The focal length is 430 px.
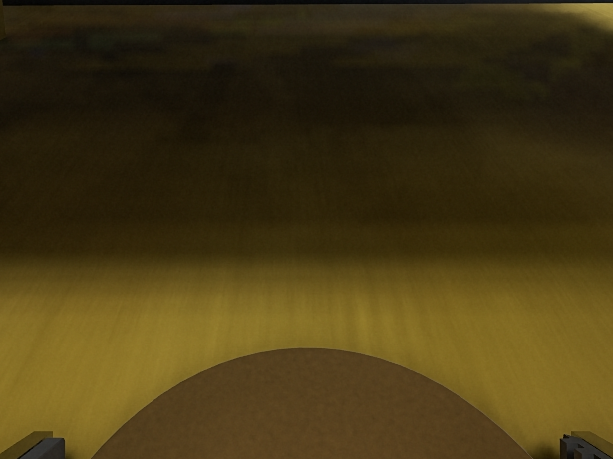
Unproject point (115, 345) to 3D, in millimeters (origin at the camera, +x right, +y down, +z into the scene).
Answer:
(-49, 30, 108)

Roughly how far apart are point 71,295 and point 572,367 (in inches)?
5.25

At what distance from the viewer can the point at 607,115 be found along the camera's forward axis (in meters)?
0.222

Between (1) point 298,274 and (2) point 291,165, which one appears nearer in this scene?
(1) point 298,274

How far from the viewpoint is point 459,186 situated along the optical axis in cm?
17.0

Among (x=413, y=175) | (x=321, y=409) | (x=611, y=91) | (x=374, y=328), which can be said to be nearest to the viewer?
(x=321, y=409)

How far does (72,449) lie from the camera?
3.46 inches

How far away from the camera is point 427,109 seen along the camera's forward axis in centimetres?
22.6

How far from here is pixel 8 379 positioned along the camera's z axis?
0.100 metres

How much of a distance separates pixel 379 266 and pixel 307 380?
1.96 inches

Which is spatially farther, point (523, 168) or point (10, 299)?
point (523, 168)

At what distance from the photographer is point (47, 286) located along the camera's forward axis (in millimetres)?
124

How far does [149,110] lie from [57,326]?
140 mm

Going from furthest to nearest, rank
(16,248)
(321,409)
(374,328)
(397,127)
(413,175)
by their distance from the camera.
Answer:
(397,127) > (413,175) > (16,248) > (374,328) > (321,409)

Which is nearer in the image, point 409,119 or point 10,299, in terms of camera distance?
point 10,299

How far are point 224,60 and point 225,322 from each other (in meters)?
0.218

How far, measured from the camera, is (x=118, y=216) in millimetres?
151

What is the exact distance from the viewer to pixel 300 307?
12.0cm

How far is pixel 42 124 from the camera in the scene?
8.11 inches

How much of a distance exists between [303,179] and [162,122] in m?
0.085

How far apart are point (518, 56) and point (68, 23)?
0.345 metres

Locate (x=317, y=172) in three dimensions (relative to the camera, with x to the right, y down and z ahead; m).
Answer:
(0.004, -0.023, 0.176)

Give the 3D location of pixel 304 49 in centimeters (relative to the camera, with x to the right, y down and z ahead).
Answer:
(-0.2, -12.5, 30.3)
